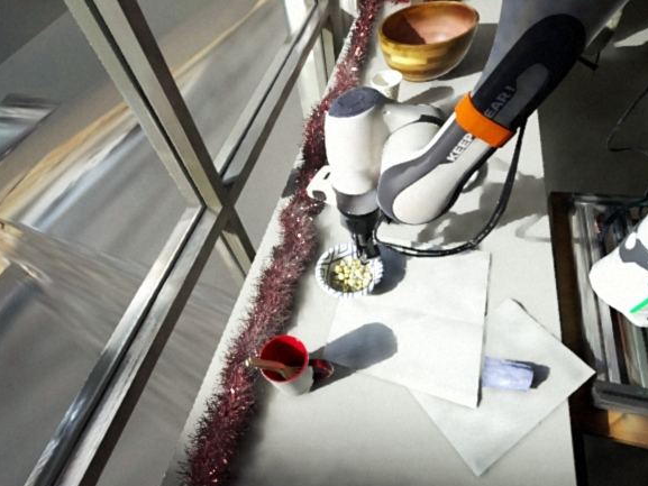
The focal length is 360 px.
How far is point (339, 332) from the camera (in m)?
0.742
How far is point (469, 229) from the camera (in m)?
0.826
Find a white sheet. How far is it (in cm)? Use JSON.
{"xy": [492, 422], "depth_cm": 59.8}
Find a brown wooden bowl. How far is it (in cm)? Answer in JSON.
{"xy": [422, 57], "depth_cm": 107.1}
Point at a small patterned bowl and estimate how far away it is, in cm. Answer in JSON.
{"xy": [325, 275], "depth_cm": 80.6}
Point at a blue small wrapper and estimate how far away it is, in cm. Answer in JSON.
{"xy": [501, 374], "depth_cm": 62.6}
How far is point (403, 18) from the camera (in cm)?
121.8
